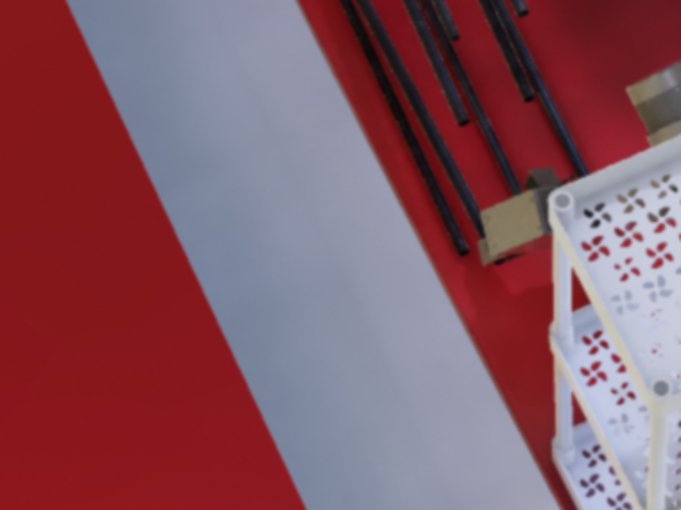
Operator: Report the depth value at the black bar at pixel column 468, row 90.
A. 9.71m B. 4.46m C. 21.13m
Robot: B.
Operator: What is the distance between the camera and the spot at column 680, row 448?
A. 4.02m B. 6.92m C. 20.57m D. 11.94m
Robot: A.
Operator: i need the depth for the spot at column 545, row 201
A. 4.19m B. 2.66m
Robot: A.
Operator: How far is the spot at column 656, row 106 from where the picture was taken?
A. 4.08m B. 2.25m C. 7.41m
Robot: A.
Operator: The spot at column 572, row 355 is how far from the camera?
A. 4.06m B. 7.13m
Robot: A.
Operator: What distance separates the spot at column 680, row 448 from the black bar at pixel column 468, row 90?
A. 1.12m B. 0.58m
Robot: B.
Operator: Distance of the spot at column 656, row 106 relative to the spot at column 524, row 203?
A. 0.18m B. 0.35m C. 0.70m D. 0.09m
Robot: A.
